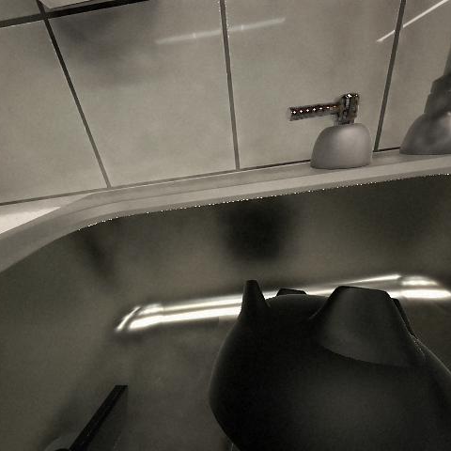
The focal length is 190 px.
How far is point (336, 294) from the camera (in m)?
0.08
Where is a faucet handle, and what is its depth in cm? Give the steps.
Pixel: (344, 108)
Endpoints: (285, 118), (357, 106)
Size in pixels = √((357 - 285)² + (118 - 106)²) = 73 px
Real size ≈ 6.7 cm
Distance = focal length × real size / size in pixels = 190 × 6.7 / 73 = 17.4 cm
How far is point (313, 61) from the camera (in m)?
0.24
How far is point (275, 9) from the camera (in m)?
0.22
